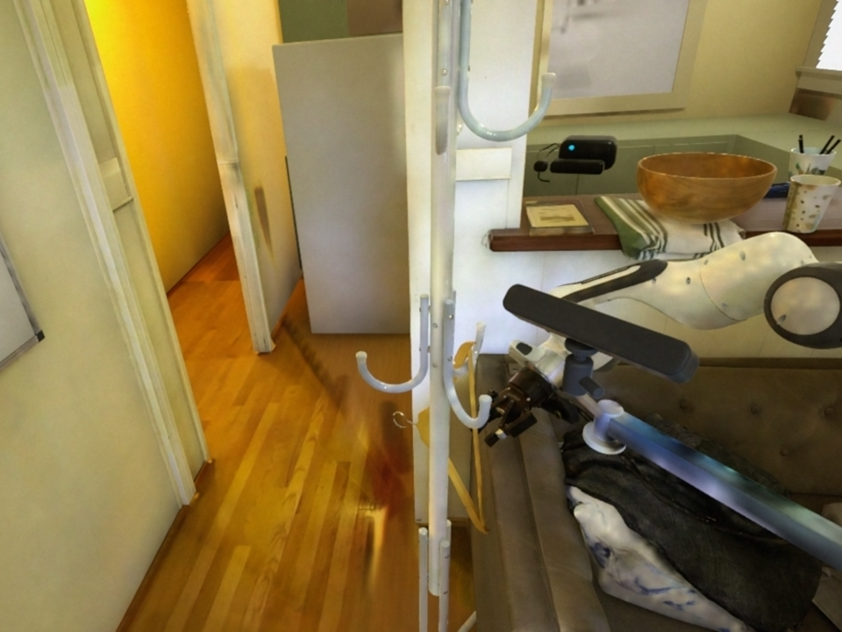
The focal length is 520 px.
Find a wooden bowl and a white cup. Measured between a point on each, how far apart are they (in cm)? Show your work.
Wooden bowl: at (744, 184), depth ~ 111.5 cm
White cup: at (811, 196), depth ~ 113.5 cm
Difference in the image plane ~ 16.2 cm
Depth difference = 113.5 - 111.5 = 2.0 cm
Distance = sqrt(difference in the image plane**2 + depth difference**2) = sqrt(16.2**2 + 2.0**2) = 16.3 cm
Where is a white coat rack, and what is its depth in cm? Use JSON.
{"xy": [448, 63], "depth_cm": 69.7}
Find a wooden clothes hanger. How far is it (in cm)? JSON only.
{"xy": [481, 520], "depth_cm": 112.9}
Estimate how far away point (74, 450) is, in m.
1.391
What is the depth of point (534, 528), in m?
0.974
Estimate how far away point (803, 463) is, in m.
1.291
